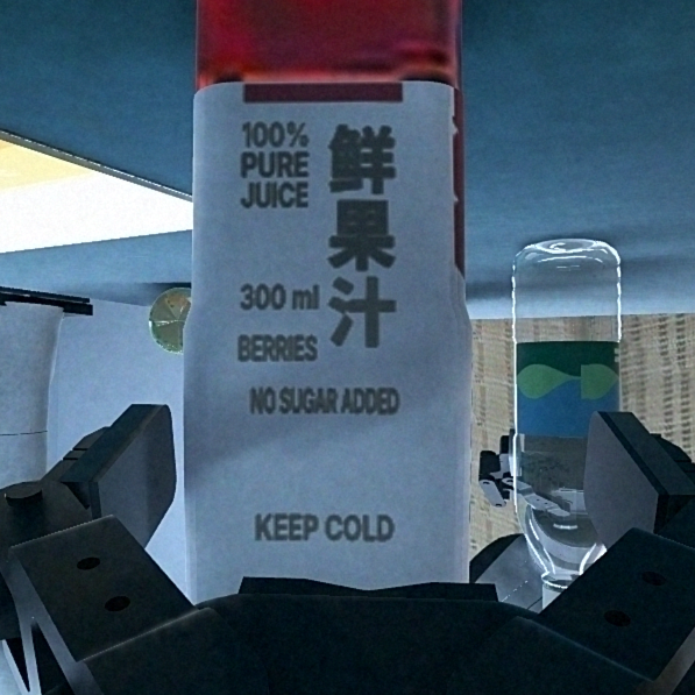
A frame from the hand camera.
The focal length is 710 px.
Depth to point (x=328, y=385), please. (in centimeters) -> Around 13.5 centimetres.
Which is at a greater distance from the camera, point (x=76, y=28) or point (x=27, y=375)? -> Point (x=27, y=375).
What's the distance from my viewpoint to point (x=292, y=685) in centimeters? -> Around 6.9 centimetres.
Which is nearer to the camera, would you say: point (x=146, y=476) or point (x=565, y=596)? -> Point (x=565, y=596).
